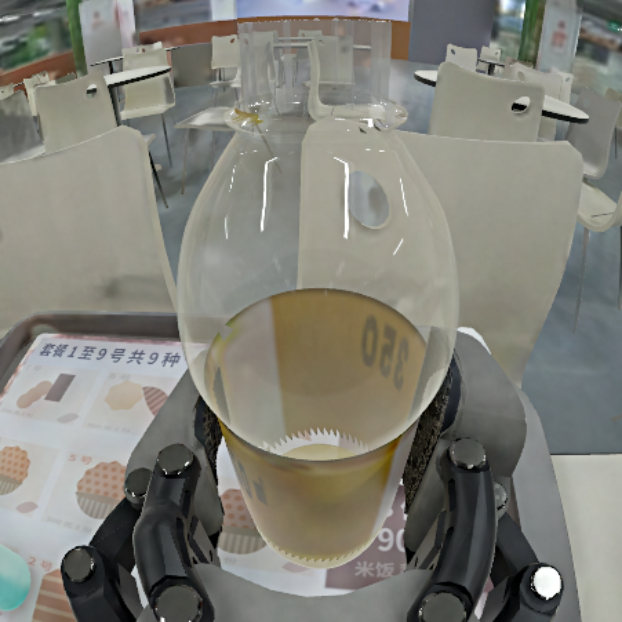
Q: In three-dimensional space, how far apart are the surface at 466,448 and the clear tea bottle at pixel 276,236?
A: 5.4 cm
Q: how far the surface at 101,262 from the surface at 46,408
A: 27.2 cm
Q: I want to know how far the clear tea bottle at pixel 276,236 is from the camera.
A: 5.9 cm
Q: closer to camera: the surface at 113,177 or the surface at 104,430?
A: The surface at 104,430
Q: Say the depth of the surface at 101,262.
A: 48.4 cm
